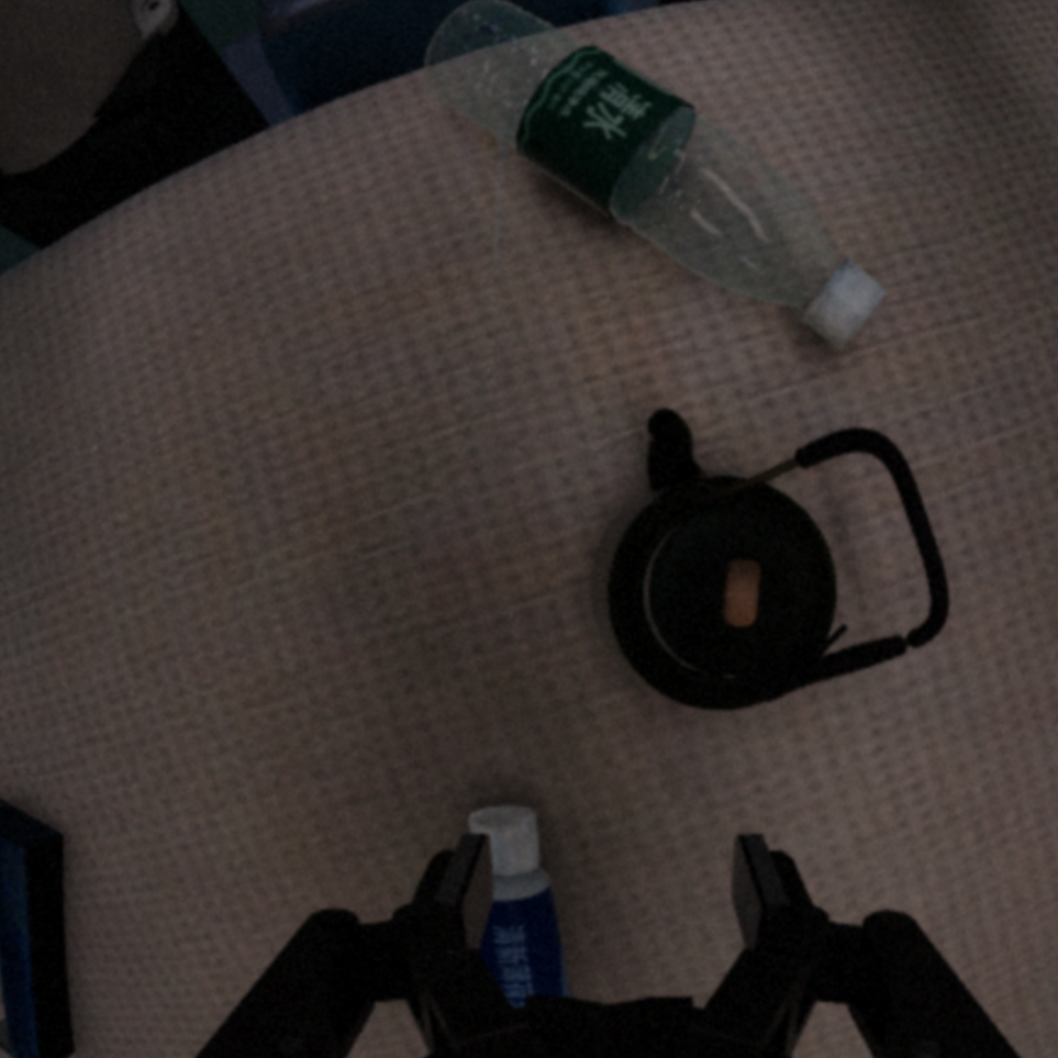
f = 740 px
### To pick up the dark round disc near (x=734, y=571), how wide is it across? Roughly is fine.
around 0.06 m

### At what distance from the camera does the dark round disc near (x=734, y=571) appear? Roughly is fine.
around 0.24 m

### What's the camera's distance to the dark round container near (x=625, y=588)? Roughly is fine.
around 0.26 m

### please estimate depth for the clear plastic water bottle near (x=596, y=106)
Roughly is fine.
around 0.27 m

